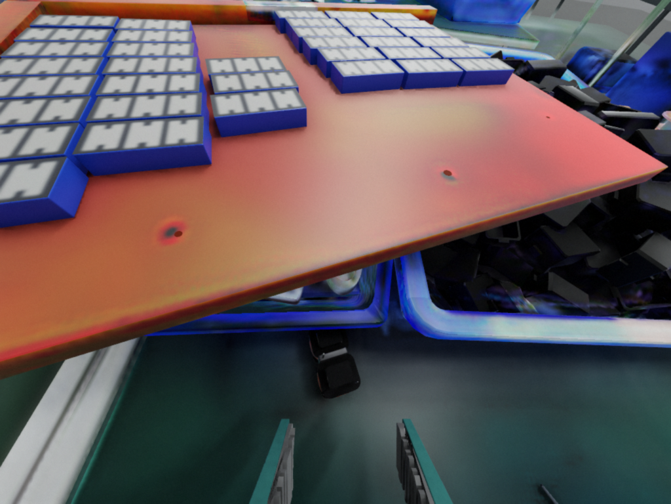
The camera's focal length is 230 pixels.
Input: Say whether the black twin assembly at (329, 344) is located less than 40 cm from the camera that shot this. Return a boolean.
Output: True
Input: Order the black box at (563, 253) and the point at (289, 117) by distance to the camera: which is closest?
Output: point at (289, 117)
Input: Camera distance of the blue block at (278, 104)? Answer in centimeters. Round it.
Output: 11
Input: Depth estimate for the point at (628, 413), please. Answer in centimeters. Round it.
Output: 20
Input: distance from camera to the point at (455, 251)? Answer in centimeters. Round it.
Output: 22
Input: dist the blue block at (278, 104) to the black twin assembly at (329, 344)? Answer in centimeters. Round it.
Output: 16
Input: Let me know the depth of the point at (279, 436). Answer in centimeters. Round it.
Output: 10
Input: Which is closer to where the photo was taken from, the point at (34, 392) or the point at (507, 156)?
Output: point at (507, 156)
